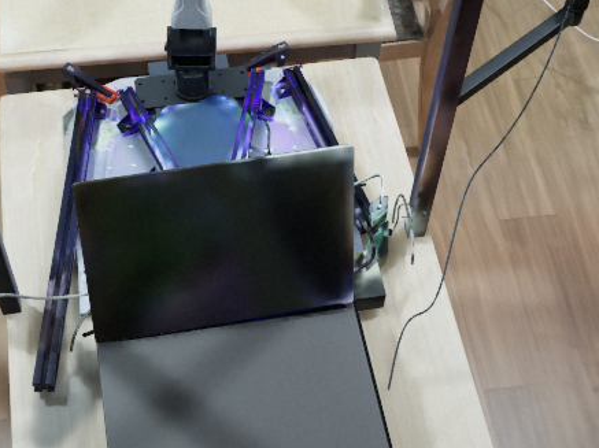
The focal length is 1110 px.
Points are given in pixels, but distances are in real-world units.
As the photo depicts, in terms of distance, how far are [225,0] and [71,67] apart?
1.157ft

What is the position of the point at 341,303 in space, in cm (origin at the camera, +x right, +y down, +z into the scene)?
(6.0, 11.3, 158.6)

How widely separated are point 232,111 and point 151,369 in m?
0.55

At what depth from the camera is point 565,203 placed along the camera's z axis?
2843mm

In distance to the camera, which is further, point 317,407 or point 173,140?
point 173,140

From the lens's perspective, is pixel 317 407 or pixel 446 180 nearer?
pixel 317 407

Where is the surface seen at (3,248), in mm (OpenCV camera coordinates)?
(-424, 35, 1582)

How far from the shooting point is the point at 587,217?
9.262 ft

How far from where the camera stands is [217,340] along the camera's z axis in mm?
1554

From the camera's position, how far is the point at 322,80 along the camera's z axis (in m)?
2.00

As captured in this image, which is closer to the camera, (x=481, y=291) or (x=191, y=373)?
(x=191, y=373)

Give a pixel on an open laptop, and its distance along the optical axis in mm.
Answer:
[241,380], 1523 mm

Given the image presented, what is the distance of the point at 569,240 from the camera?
2.78 meters

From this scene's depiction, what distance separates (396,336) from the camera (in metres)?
1.72

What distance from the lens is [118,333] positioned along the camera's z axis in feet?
5.05

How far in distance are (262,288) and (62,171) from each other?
499 millimetres

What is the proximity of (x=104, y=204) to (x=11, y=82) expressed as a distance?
2.405ft

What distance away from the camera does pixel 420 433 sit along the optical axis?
1.63 metres
